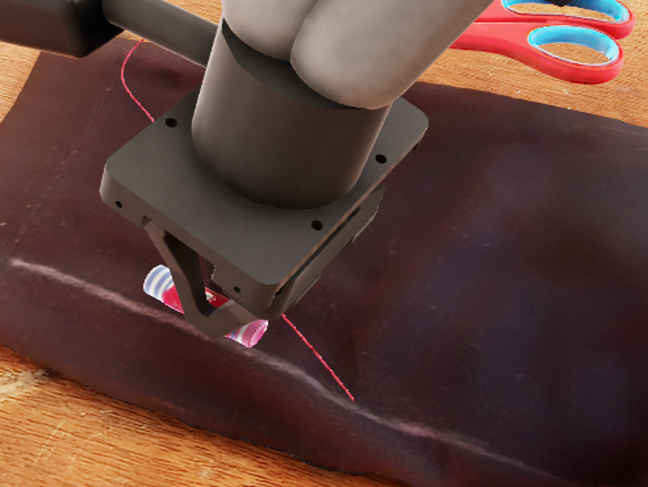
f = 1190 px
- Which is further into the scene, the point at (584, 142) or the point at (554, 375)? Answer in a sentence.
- Of the point at (584, 142) and the point at (554, 375), the camera is farther from the point at (584, 142).
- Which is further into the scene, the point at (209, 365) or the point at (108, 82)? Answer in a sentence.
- Of the point at (209, 365) and the point at (108, 82), the camera is farther from the point at (108, 82).
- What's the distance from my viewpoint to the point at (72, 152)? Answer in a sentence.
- Seen from the camera, the point at (72, 152) lies at a depth of 56.4 cm.
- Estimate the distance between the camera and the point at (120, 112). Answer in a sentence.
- The distance from the camera to the point at (120, 112) comes out to 58.6 cm.
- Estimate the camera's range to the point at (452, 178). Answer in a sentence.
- The range from the camera to the point at (452, 178) is 56.8 cm.
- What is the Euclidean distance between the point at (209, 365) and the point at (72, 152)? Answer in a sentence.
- Measured in 3D, the distance from the point at (209, 365) to the point at (72, 152) is 14.8 cm.
